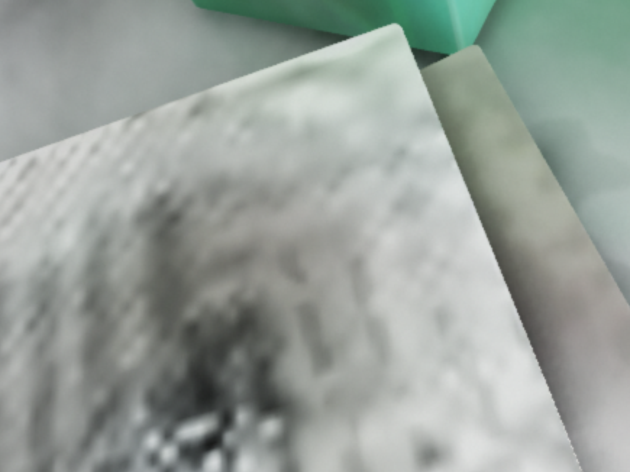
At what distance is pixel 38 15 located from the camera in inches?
7.44

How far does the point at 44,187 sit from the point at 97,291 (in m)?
0.026

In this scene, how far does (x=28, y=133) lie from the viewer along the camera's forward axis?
0.163 metres

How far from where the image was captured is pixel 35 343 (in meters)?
0.087

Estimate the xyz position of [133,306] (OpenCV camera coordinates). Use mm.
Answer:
(-24, 12, 82)

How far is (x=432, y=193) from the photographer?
6.8 centimetres

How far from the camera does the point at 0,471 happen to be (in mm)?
77

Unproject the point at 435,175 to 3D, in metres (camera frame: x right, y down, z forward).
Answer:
(0.018, -0.007, 0.069)

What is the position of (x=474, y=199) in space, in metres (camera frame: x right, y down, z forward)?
(0.024, -0.005, 0.071)

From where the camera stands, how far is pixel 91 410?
75 mm

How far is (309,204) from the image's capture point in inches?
3.00

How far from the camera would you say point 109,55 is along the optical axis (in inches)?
6.49

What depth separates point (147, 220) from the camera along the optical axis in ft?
0.292
